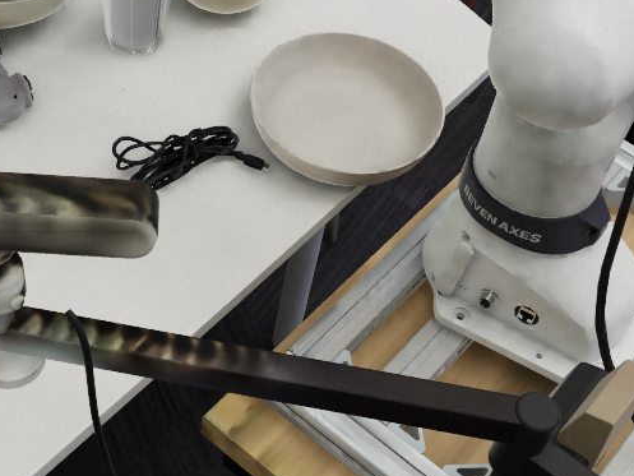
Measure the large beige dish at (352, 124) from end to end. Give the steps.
True size ≈ 21.8 cm
Edge pixels: (251, 109), (444, 109)
Size in the image = 444 − 251 = 193 px
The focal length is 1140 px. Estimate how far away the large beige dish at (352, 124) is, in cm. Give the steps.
Distance from the camera = focal length × true size ÷ size in the image = 1140 × 21.8 ÷ 193 = 128.8 cm
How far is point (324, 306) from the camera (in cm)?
110.9
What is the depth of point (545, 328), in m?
1.02
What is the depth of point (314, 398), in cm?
67.8
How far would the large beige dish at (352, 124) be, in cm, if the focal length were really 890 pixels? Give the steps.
Distance from the camera = focal length × true size ÷ size in the image = 890 × 21.8 ÷ 193 = 100.5 cm
